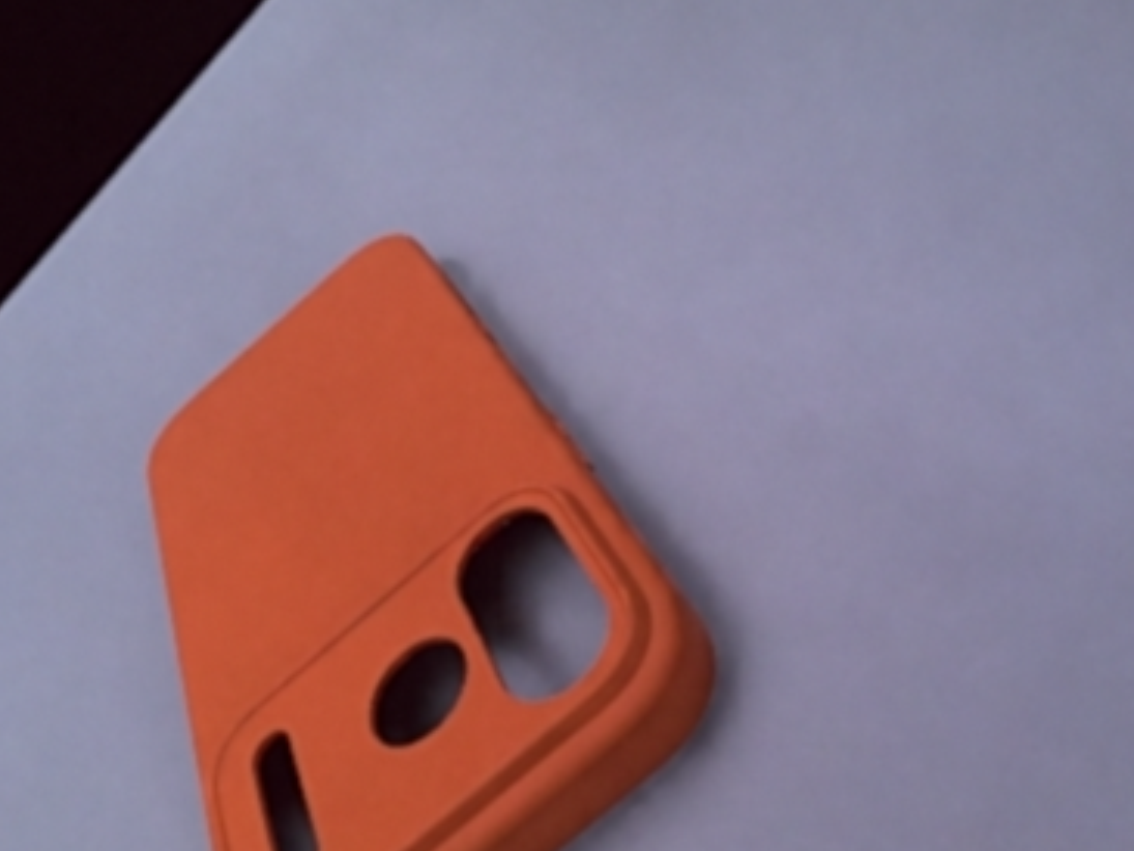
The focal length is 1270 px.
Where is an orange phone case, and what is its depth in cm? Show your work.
Location: (371, 548)
Opposite edges: (195, 756), (585, 456)
Apparent span = sqrt((585 - 195)**2 + (756 - 456)**2) = 492 px
True span ~ 7.5 cm
Depth = focal length * true span / apparent span = 1270 * 7.5 / 492 = 19.4 cm
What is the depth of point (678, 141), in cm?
24.2
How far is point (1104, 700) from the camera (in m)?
0.129
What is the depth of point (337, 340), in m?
0.248
